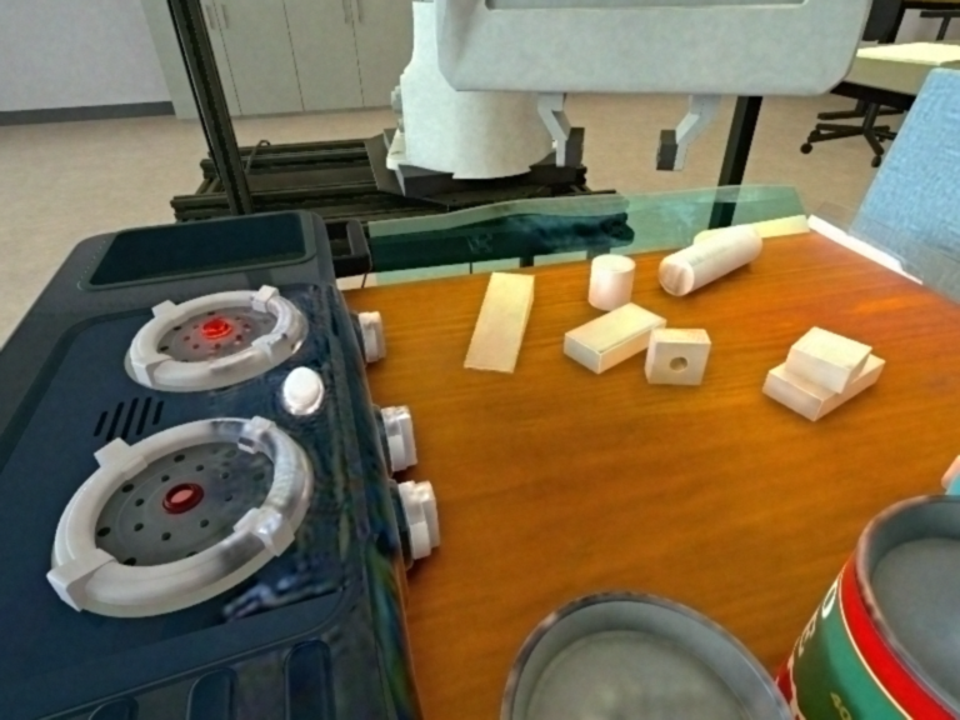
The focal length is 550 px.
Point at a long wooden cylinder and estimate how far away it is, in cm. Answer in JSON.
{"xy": [706, 264], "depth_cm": 38.9}
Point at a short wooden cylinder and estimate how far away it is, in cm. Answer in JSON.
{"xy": [603, 291], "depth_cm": 37.8}
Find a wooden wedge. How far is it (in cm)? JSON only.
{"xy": [511, 310], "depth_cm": 36.4}
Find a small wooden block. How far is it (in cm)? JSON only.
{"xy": [686, 355], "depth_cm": 30.3}
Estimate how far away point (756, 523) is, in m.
0.24
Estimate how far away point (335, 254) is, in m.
0.56
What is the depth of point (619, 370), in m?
0.33
